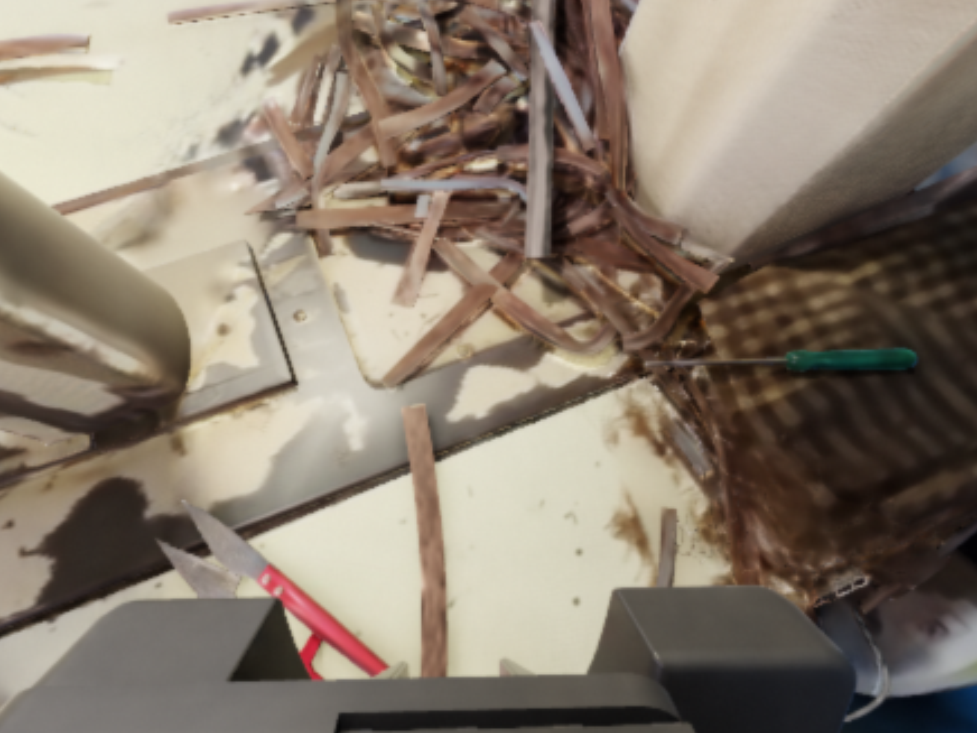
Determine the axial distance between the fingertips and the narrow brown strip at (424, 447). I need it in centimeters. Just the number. 6.8
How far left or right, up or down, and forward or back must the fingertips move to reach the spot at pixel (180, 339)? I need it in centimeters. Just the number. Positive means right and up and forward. [-11.8, 9.6, 8.1]
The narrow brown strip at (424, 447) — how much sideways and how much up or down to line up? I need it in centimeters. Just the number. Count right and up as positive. [-1.2, 5.0]
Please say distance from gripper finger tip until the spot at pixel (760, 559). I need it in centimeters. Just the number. 13.9
